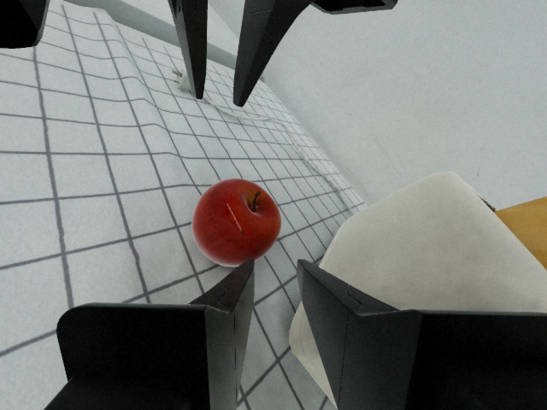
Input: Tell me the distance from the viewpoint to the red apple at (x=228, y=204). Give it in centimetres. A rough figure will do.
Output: 14 centimetres
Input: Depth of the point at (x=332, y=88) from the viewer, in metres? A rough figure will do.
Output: 0.52 metres
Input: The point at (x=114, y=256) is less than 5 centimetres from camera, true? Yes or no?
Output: no
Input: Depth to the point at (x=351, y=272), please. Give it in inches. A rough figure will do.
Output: 6 inches
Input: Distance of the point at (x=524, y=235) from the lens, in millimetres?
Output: 150 millimetres
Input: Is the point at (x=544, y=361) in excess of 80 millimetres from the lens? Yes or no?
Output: no
